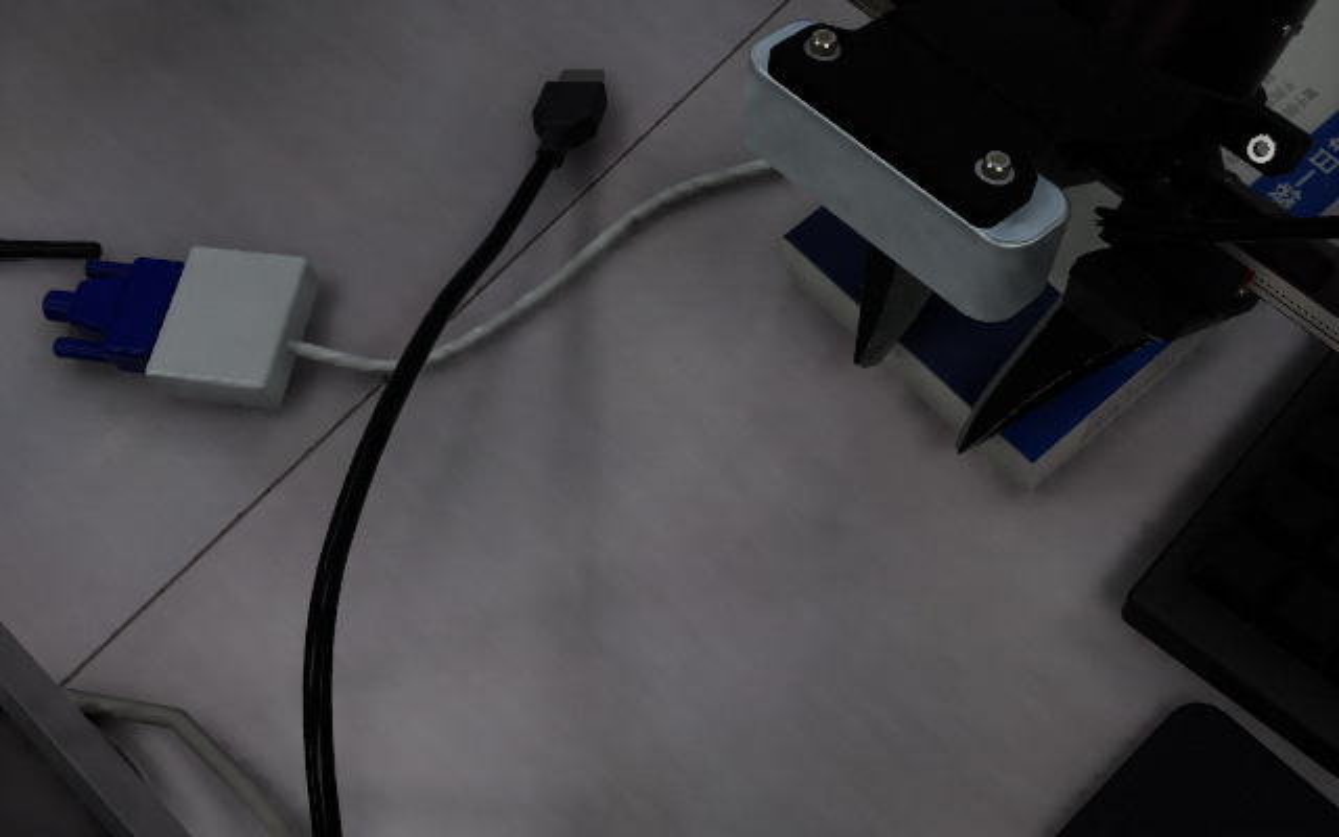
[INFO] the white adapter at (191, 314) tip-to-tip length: 0.084 meters
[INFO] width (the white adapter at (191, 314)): 0.040 meters
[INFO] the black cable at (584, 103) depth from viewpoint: 0.487 meters
